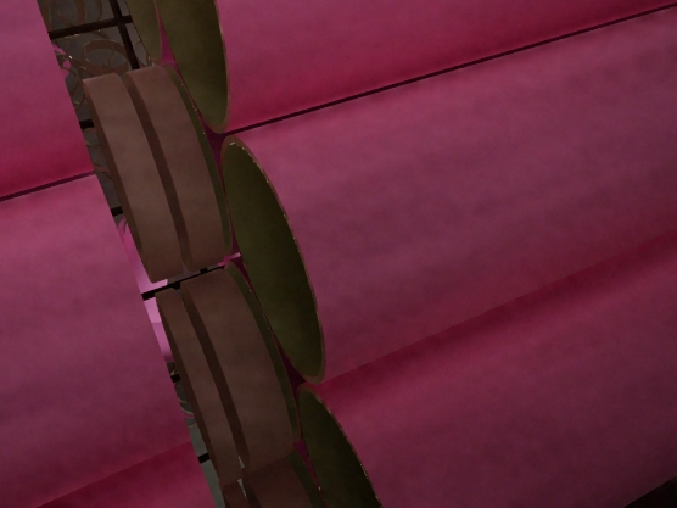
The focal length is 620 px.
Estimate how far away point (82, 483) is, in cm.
10.3
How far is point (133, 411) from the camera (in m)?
0.10
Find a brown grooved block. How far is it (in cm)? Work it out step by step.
Position in the image: (161, 254)
Edges: (101, 75), (169, 278)
Size in pixels = √((169 − 101)² + (278 − 75)²) = 214 px
Actual size ≈ 5.0 cm
Distance from the camera = focal length × actual size ÷ size in pixels = 620 × 5.0 ÷ 214 = 14.5 cm
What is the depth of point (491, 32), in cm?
13.0
